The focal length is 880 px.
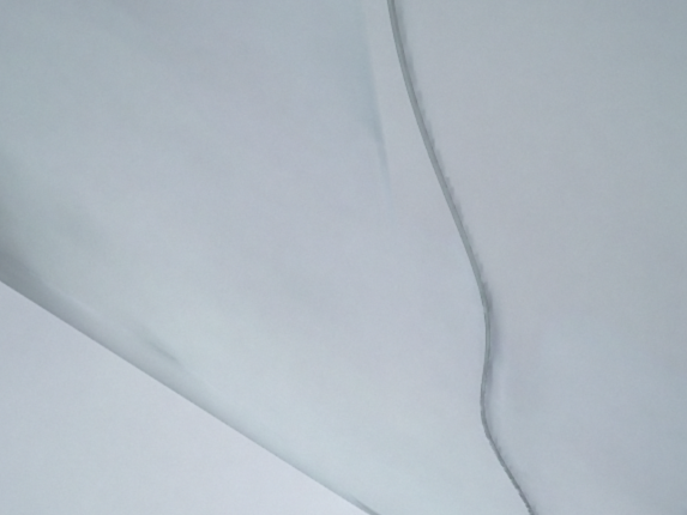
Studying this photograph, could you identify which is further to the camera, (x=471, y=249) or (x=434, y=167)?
(x=471, y=249)

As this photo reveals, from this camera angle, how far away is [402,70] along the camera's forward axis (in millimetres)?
340

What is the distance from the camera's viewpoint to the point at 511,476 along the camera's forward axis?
1.679 feet

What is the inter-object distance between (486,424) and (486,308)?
10.6 cm

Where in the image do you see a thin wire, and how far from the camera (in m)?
(519, 491), 0.517 m

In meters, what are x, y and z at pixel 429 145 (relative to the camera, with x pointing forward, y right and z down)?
(0.360, 0.035, -0.045)

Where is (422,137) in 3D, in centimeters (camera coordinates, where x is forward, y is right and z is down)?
(35.8, 3.2, -4.9)

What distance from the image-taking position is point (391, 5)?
32.1 cm

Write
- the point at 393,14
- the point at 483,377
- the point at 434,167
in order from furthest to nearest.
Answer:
the point at 483,377, the point at 434,167, the point at 393,14

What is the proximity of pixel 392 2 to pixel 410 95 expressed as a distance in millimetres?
39

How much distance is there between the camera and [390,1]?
320 mm

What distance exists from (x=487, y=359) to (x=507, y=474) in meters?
0.107

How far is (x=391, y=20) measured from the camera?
0.326 meters

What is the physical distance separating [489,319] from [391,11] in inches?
6.29

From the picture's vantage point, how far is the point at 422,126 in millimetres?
355

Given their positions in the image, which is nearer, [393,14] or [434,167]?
[393,14]

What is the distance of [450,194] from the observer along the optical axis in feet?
1.229

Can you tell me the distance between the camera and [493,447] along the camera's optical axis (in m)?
0.500
